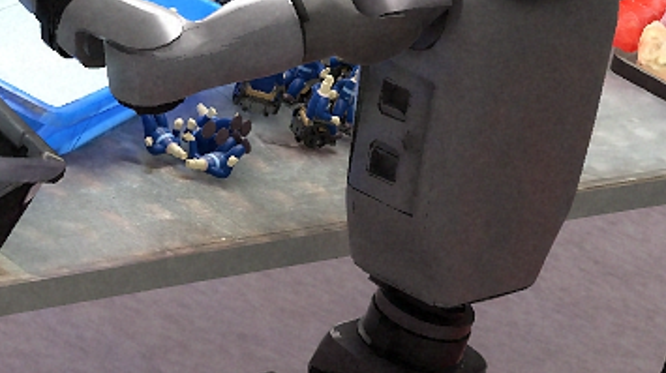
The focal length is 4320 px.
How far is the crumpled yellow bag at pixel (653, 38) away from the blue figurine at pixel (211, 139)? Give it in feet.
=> About 2.2 ft
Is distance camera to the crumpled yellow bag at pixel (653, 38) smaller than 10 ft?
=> No
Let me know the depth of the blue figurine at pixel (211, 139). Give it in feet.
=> About 12.2 ft
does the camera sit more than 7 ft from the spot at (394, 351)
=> Yes
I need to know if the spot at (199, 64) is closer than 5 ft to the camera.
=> No
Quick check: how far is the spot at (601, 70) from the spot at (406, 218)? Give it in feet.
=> About 0.7 ft
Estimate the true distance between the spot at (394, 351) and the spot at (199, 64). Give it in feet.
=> About 1.2 ft
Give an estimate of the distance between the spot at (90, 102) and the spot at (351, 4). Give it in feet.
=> About 1.1 ft
